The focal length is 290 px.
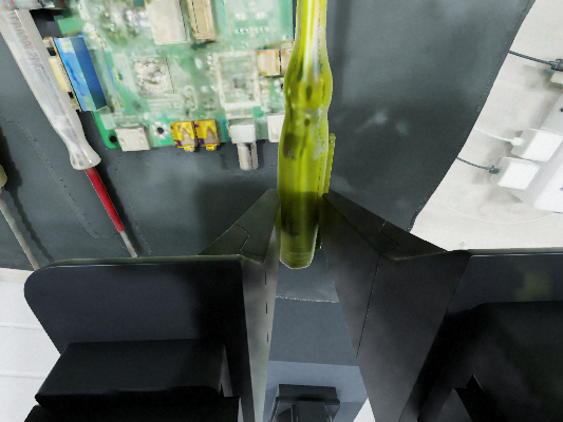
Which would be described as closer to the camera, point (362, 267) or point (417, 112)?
point (362, 267)

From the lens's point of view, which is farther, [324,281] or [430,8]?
[324,281]

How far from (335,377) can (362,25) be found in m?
0.29

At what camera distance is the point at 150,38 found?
130mm

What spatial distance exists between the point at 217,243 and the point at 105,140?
0.411ft

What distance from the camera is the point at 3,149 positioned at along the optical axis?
157 mm

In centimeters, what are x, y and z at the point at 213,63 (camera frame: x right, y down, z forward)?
(-3.2, -6.9, 13.7)

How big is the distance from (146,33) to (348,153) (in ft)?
0.38

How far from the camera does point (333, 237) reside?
9.1 cm

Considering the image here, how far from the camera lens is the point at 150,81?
13.8 cm

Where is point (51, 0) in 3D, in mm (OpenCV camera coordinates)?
(-91, -83, 115)

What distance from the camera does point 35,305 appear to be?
0.128ft

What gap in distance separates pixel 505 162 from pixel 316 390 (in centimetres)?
45.1

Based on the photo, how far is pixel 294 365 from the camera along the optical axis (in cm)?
27.7

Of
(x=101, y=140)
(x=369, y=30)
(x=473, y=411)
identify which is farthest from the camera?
(x=101, y=140)

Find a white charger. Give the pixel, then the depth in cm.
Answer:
[530, 149], 44.3 cm

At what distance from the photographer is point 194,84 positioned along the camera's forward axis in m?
0.14

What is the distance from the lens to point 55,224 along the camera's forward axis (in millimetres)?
183
